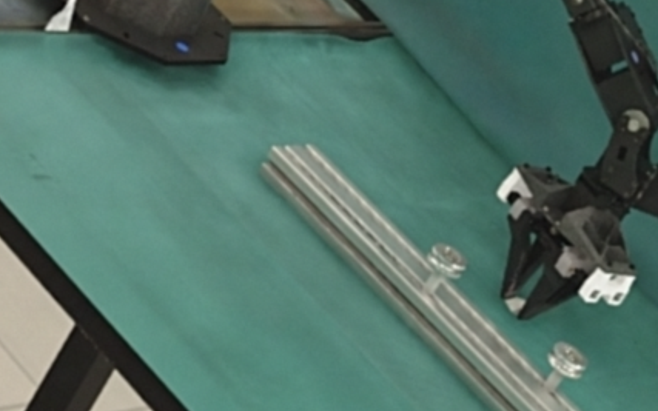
(1) What distance is the silver aluminium rail at (362, 231) from the camera at?
Options: 2.19m | 3.51m
Solution: 2.19m
(2) distance from camera to the spot at pixel (119, 57)?
Options: 4.53m | 2.29m | 8.98m
Solution: 2.29m
(3) how far away is the spot at pixel (419, 356) from the camera in this shot
Options: 1.06m | 2.12m
Solution: 2.12m
(4) In this picture, how far from the camera is the spot at pixel (339, 117)?
Options: 1.53m | 2.43m
Solution: 2.43m
(5) Depth order question: does the spot at pixel (412, 51) come after the spot at pixel (335, 253) going away from the camera?
Options: No | Yes
Solution: Yes
(6) What's farther from the viewpoint: the spot at pixel (255, 100) or the spot at pixel (114, 393)?
Options: the spot at pixel (114, 393) | the spot at pixel (255, 100)
Solution: the spot at pixel (114, 393)
(7) What's the spatial distance between the silver aluminium rail at (362, 231) and the spot at pixel (114, 393)?
Options: 0.59m | 1.12m | 0.31m | 0.17m
Solution: 1.12m
